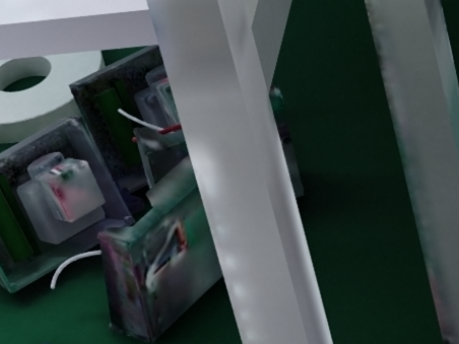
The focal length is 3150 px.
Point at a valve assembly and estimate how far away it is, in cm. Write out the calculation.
Position in the image: (17, 197)
Opposite edges: (9, 148), (71, 261)
Size in pixels = √((71 − 9)² + (261 − 148)²) = 129 px
Actual size ≈ 8.1 cm
Depth = focal length × actual size ÷ size in pixels = 3150 × 8.1 ÷ 129 = 197.8 cm
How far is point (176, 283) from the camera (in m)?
1.89
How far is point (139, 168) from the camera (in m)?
2.03
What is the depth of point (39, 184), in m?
1.95
